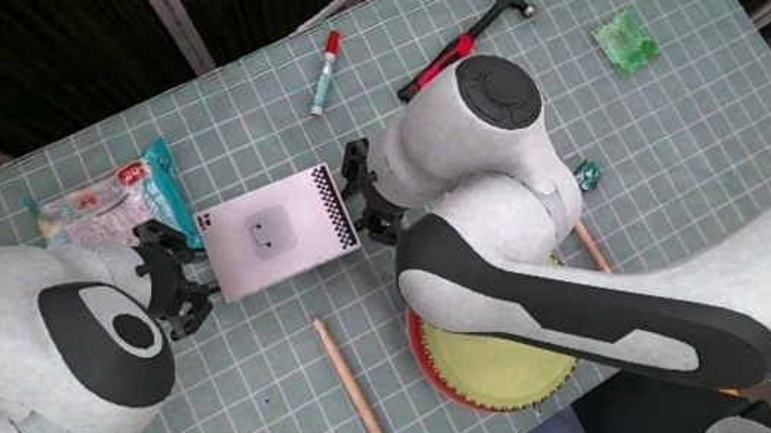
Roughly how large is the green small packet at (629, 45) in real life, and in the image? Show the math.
True span ≈ 9.4 cm
Opposite edges: (609, 19), (642, 63)
Apparent span = sqrt((642 - 609)^2 + (63 - 19)^2) = 55 px
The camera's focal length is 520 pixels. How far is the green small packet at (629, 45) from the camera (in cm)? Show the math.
Distance = focal length * true span / apparent span = 520 * 9.4 / 55 = 88.9 cm
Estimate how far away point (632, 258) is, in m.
0.815
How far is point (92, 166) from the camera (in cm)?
75.4
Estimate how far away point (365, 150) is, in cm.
60.9
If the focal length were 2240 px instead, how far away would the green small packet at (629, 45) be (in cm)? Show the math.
Distance = focal length * true span / apparent span = 2240 * 9.4 / 55 = 382.8 cm
